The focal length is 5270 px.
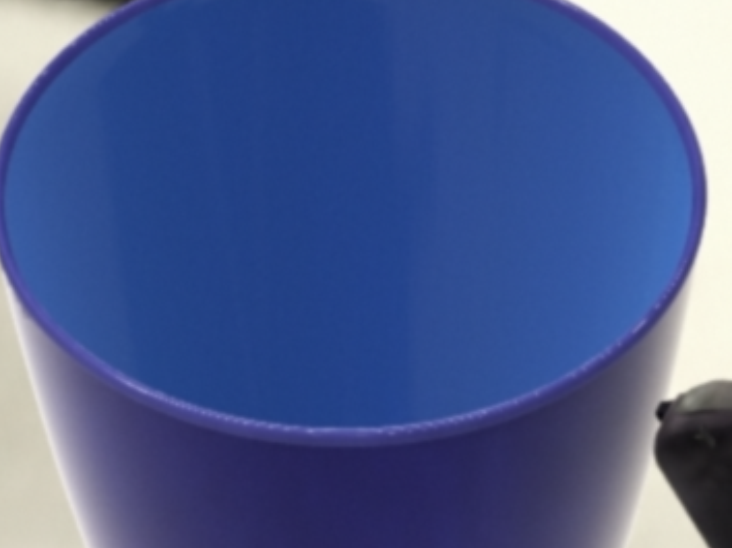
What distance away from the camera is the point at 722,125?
69.6 centimetres

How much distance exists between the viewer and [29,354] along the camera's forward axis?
567 millimetres

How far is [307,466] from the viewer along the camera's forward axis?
546 millimetres

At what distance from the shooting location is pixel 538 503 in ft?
1.839

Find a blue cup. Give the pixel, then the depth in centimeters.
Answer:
(294, 451), 54.5 centimeters

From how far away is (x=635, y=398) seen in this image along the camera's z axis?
1.843 ft
